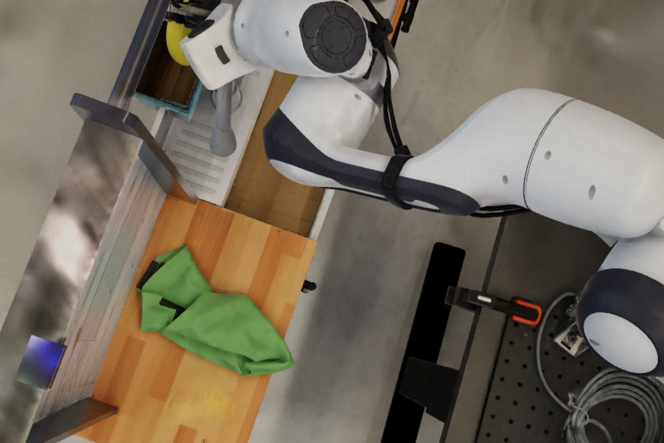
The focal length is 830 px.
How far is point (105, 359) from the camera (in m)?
1.255
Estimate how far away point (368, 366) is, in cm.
185.7
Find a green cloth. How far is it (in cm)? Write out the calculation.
Location: (234, 330)
Opposite edges: (145, 272), (265, 373)
Apparent span = √((265 - 145)² + (373 - 272)²) = 157 px
Real span ≈ 23.8 cm
Depth = focal length × real span / apparent span = 830 × 23.8 / 157 = 125.8 cm
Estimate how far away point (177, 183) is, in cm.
110.1
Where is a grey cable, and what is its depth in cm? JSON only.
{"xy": [537, 354], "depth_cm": 112.8}
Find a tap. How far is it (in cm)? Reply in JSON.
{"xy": [220, 146], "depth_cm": 115.3}
